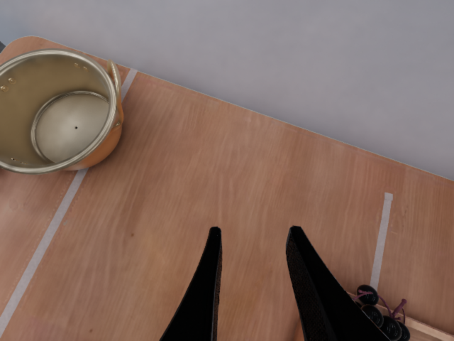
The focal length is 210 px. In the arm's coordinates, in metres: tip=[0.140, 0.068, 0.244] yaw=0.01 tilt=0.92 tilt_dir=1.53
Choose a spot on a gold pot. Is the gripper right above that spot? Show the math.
Gold pot: at (45, 85)
Where the gripper would land: (229, 227)
Gap right in the picture: about -0.266 m
Gap up in the picture: about 0.197 m
Picture right, in the arm's axes = (cos(yaw), sin(yaw)) = (cos(0.01), sin(0.01)) = (1.000, 0.010)
Picture up, in the arm's axes = (-sin(yaw), cos(yaw)) = (-0.010, 1.000)
Move = gap right * picture right + gap up * picture up = -0.266 * (1.000, 0.010) + 0.197 * (-0.010, 1.000) = (-0.268, 0.194) m
New position = tip + move = (0.140, 0.068) + (-0.268, 0.194) = (-0.128, 0.262) m
Length of the move = sqrt((-0.268)^2 + 0.194^2) = 0.331 m
Lined up (within 0.02 m)? 0.331 >= 0.02, so no
